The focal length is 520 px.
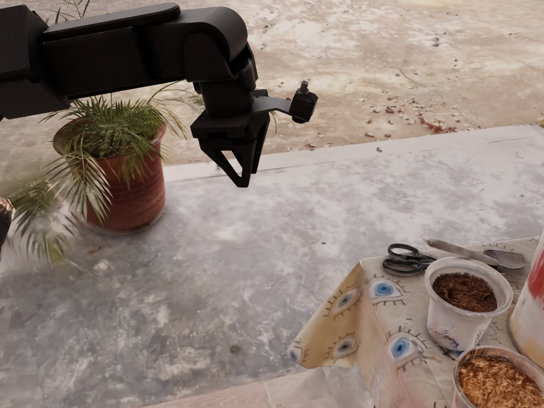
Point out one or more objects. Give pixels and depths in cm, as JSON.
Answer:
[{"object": "hand trowel", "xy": [506, 262], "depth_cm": 91.6}, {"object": "terracotta pot", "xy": [121, 202], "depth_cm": 212.4}, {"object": "black scissors", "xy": [406, 260], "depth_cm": 94.1}]

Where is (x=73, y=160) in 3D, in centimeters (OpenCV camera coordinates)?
(-75.3, -16.4, 197.2)

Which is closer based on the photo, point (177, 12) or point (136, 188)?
point (177, 12)

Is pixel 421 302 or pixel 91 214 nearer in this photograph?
pixel 421 302

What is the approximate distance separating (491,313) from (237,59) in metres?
0.471

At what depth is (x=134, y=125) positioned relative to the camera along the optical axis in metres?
1.967

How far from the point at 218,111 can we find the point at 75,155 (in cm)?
171.0

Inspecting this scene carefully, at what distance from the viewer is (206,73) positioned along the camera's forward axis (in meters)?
0.559

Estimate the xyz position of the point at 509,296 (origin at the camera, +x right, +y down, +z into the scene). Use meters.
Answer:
(0.334, 0.130, 0.731)

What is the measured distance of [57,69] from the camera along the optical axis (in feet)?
1.883

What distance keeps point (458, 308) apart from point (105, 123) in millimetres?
1697

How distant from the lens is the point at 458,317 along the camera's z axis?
73.0cm

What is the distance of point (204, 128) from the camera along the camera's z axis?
0.584 meters

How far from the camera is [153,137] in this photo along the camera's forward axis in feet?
7.411

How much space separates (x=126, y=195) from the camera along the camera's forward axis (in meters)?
2.113

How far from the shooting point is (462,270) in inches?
31.52

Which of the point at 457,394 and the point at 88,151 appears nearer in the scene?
the point at 457,394

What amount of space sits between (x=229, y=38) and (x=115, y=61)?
132 millimetres
